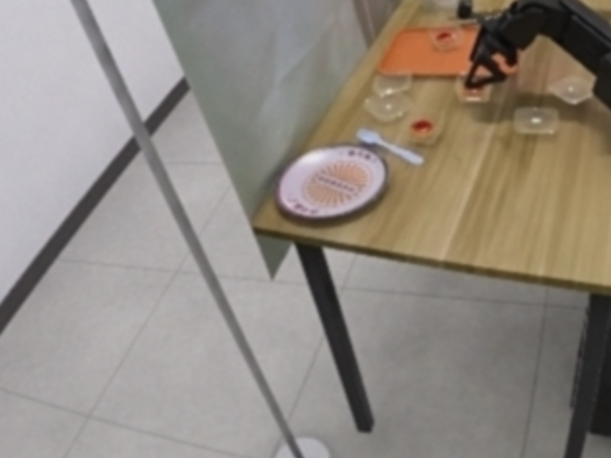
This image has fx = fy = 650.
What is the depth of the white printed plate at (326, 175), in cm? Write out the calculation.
Physical span ≈ 19.7 cm
Opposite edges: (274, 195), (389, 166)
Span in pixels = √((389 − 274)² + (195 − 166)²) = 119 px
Distance from the camera = focal length × physical span ÷ span in pixels = 650 × 19.7 ÷ 119 = 107.6 cm
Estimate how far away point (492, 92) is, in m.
1.136
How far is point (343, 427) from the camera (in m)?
1.573
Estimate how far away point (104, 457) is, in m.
1.728
